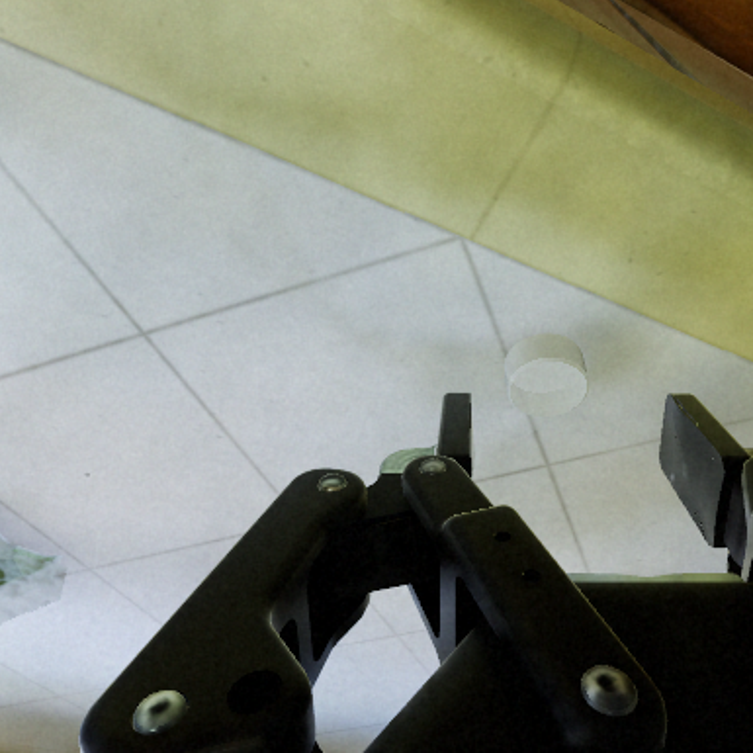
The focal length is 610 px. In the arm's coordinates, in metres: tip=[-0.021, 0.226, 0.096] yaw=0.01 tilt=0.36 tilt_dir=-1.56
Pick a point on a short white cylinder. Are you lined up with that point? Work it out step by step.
Short white cylinder: at (536, 386)
Spot straight below the gripper: (545, 327)
Gap right in the picture ≈ -0.003 m
Gap up in the picture ≈ -0.014 m
Picture right, in the arm's axes = (cos(yaw), sin(yaw)) = (cos(0.01), sin(0.01)) = (1.000, 0.010)
Picture up, in the arm's axes = (-sin(yaw), cos(yaw)) = (-0.010, 1.000)
Move = gap right × picture right + gap up × picture up = -0.003 × (1.000, 0.010) + (-0.014) × (-0.010, 1.000) = (-0.003, -0.014) m
New position = tip + move = (-0.021, 0.226) + (-0.003, -0.014) = (-0.024, 0.212) m
Distance to move = √((-0.003)² + (-0.014)²) = 0.014 m
Lined up (within 0.02 m)? 0.014 < 0.02, so yes
